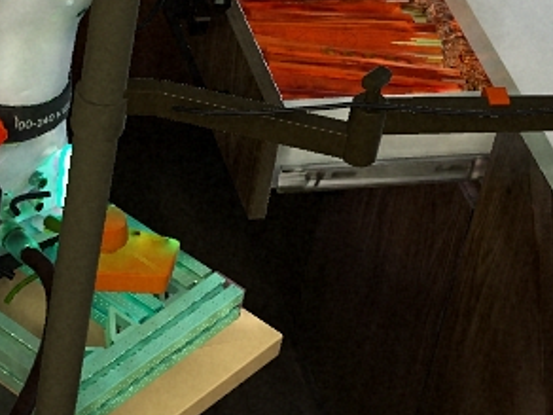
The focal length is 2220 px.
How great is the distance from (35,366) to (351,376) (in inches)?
37.44

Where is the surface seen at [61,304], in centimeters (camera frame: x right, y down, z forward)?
(-17.5, 7.9, 181.9)

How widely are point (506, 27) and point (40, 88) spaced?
0.60 m

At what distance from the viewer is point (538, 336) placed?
7.710 ft

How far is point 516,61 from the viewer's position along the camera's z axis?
2393 mm

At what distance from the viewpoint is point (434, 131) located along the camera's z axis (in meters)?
1.71

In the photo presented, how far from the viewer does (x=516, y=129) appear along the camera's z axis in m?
1.73

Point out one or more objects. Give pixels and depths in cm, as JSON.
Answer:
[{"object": "orange-red packet", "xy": [383, 40], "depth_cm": 261.4}]

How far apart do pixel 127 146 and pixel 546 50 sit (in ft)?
4.12

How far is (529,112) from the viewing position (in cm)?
170.6

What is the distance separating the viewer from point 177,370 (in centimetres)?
214.2

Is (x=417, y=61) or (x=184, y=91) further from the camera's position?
(x=417, y=61)

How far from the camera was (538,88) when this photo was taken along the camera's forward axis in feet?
7.74

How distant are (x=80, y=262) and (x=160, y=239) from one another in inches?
15.85

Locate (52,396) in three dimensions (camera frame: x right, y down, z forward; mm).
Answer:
(-190, 160, 1883)

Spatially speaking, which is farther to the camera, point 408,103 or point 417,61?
point 417,61

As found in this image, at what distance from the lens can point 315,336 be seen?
3046 mm
